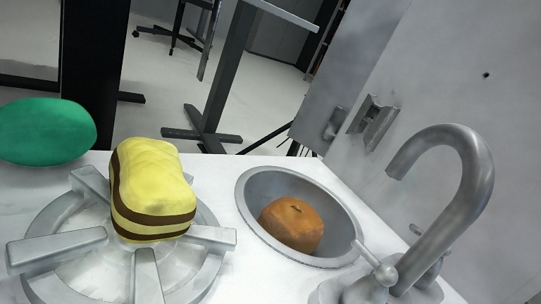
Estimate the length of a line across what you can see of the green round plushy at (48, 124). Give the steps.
True span ≈ 5.7 cm
Endpoints: (48, 97), (48, 166)
Span in pixels = 166 - 97 = 69 px
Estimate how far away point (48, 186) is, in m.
0.22
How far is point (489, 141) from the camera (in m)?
0.29
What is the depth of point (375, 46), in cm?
58.9
